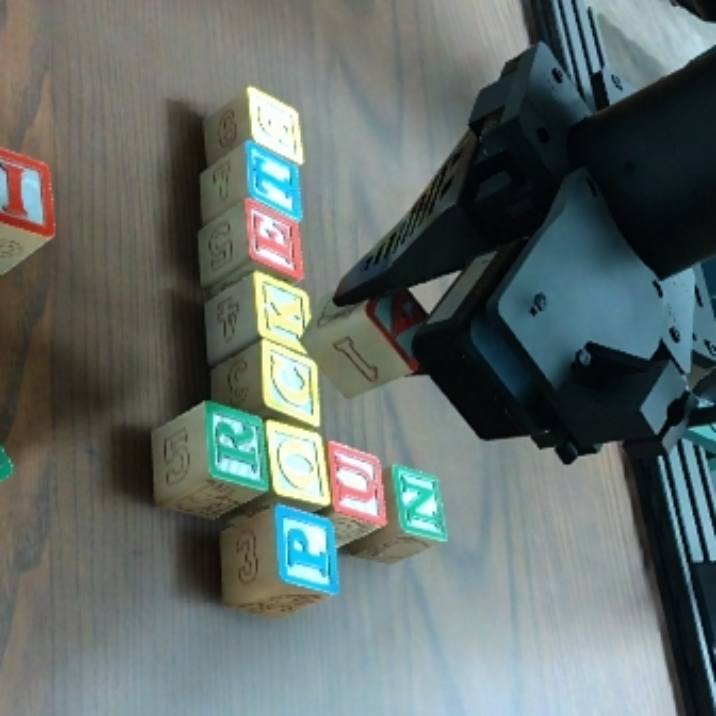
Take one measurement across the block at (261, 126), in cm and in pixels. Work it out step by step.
Actual size ≈ 4.2 cm
Endpoints: (202, 128), (298, 126)
Apparent size = √((298 - 202)² + (128 - 126)²) = 96 px
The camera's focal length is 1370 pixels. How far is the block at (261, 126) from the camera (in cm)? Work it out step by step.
Distance = focal length · actual size / apparent size = 1370 · 4.2 / 96 = 59.9 cm
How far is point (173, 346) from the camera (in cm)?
53.5
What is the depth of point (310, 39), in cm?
71.0
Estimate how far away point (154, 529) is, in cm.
48.8
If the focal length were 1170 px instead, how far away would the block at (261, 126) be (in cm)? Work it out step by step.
Distance = focal length · actual size / apparent size = 1170 · 4.2 / 96 = 51.2 cm
